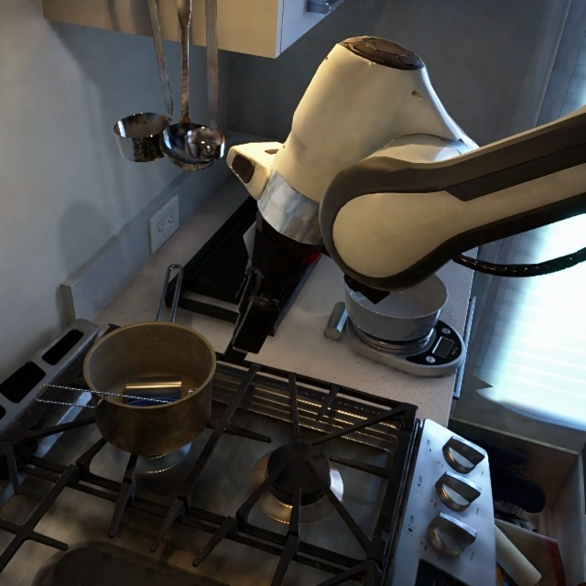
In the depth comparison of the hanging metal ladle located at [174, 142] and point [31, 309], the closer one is the hanging metal ladle located at [174, 142].
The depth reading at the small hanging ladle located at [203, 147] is 0.800 meters.
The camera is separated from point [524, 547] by 1.615 meters.
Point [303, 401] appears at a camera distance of 1.061 meters.
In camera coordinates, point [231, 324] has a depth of 1.205 meters.
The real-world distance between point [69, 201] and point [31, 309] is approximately 0.179 meters.
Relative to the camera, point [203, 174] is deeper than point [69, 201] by 0.454 meters.
